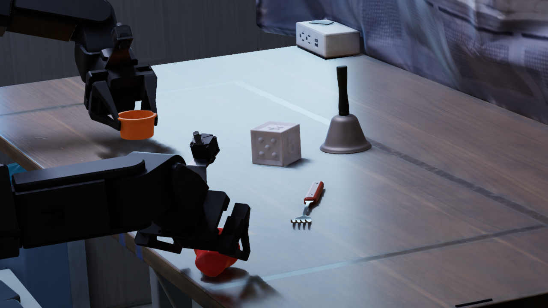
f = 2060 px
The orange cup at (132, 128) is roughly 0.05 meters across.
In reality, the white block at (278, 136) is 0.07 meters wide.
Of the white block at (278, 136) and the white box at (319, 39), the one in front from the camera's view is the white block.
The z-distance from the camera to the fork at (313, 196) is 2.79 meters.
